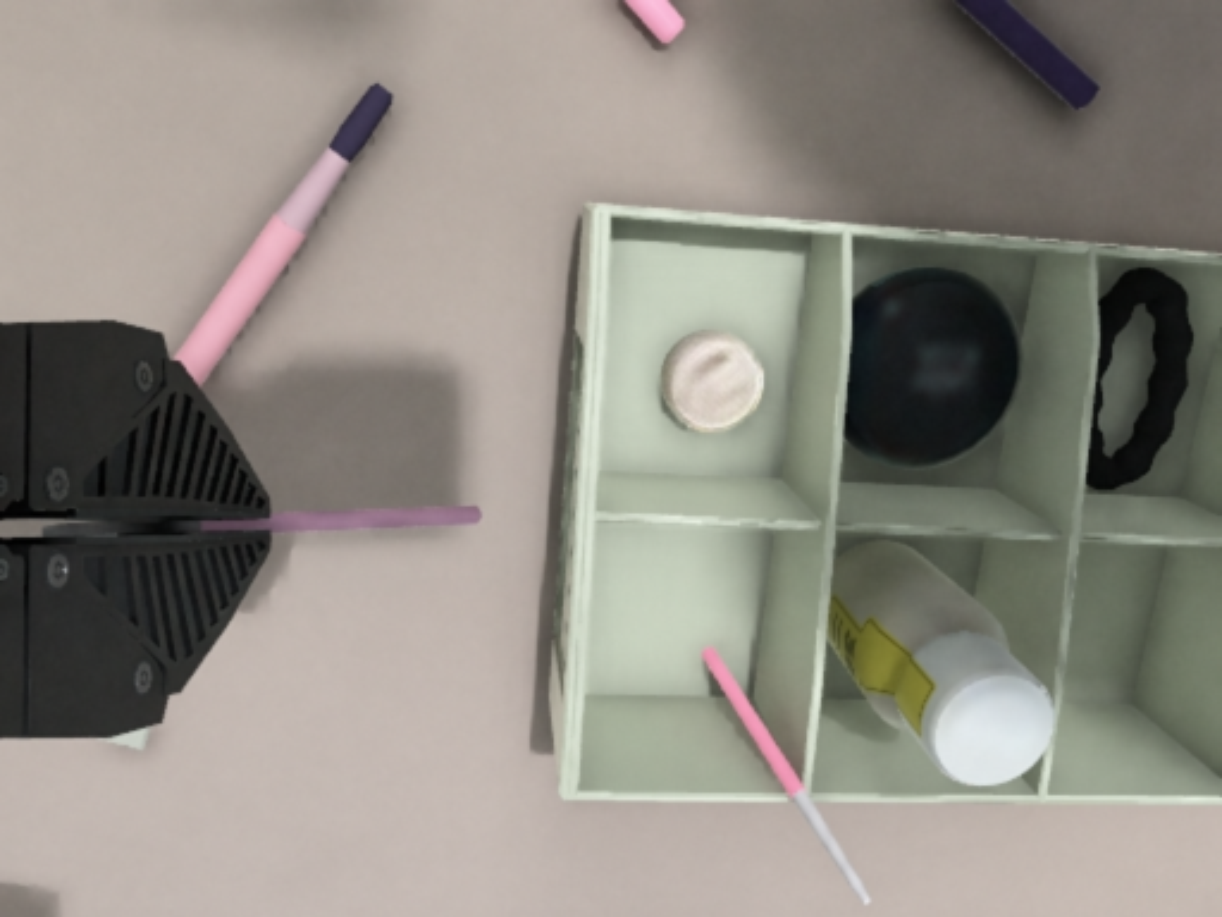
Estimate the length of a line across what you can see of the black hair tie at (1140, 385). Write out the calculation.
Physical span ≈ 7.0 cm
Edges: (1134, 479), (1149, 267)
Span in pixels = √((1149 − 1134)² + (479 − 267)²) = 213 px
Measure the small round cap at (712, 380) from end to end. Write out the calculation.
Physical span ≈ 3.2 cm
Edges: (712, 329), (712, 432)
Span in pixels = 432 − 329 = 103 px
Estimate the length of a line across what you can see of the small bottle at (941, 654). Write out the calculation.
Physical span ≈ 4.5 cm
Edges: (880, 716), (987, 609)
Span in pixels = √((987 − 880)² + (716 − 609)²) = 151 px
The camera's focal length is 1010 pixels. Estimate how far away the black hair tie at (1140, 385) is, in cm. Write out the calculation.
Distance from the camera = focal length × physical span ÷ span in pixels = 1010 × 7.0 ÷ 213 = 33.2 cm
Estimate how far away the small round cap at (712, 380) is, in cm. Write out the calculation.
Distance from the camera = focal length × physical span ÷ span in pixels = 1010 × 3.2 ÷ 103 = 31.4 cm
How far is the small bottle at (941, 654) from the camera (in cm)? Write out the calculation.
Distance from the camera = focal length × physical span ÷ span in pixels = 1010 × 4.5 ÷ 151 = 30.1 cm
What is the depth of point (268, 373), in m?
0.316
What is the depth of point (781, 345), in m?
0.327
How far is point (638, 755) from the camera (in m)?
0.317
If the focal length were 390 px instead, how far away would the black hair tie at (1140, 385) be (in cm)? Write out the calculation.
Distance from the camera = focal length × physical span ÷ span in pixels = 390 × 7.0 ÷ 213 = 12.8 cm
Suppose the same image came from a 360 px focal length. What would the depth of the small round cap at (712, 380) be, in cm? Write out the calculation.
Distance from the camera = focal length × physical span ÷ span in pixels = 360 × 3.2 ÷ 103 = 11.2 cm
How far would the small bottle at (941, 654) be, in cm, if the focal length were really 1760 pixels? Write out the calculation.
Distance from the camera = focal length × physical span ÷ span in pixels = 1760 × 4.5 ÷ 151 = 52.5 cm
